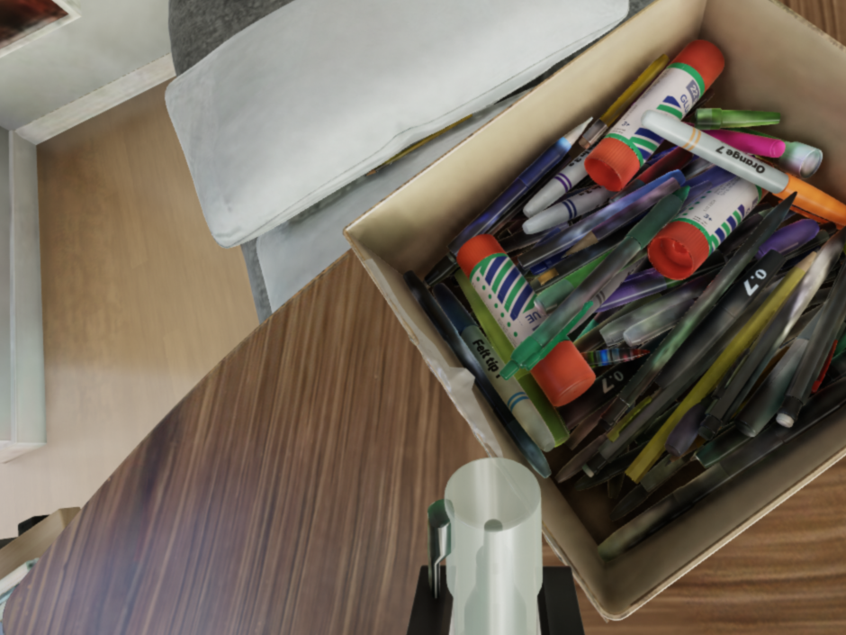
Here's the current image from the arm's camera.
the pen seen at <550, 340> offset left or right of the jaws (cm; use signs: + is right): 2.5
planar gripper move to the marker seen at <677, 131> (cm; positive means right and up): 9.2, 11.7
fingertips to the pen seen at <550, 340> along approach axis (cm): 15.0
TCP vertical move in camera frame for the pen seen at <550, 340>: up
